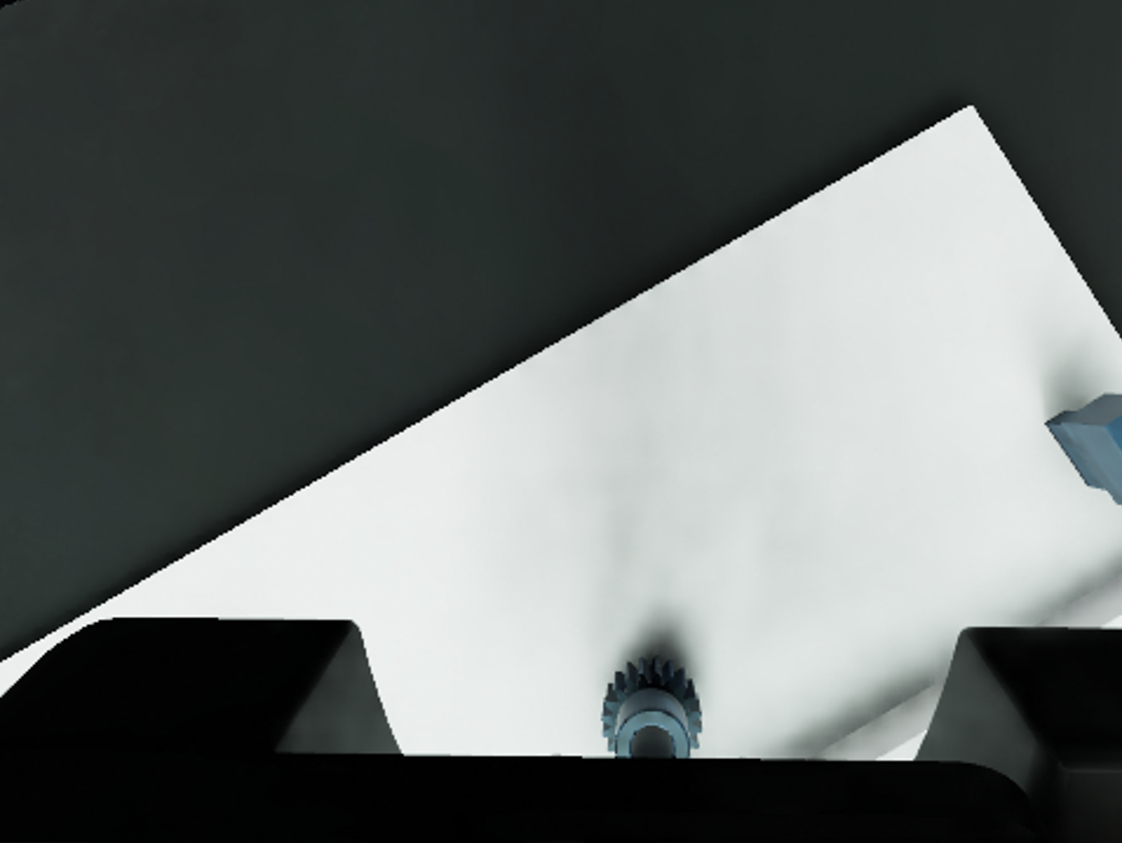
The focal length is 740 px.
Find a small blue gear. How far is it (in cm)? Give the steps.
Position in the image: (649, 712)
Endpoints: (603, 706), (701, 706)
Size in pixels = 701 - 603 = 98 px
True size: about 2.2 cm
Distance = focal length * true size / size in pixels = 740 * 2.2 / 98 = 16.6 cm
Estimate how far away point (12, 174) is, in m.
0.193
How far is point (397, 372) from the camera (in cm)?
18.6
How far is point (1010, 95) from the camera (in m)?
0.187
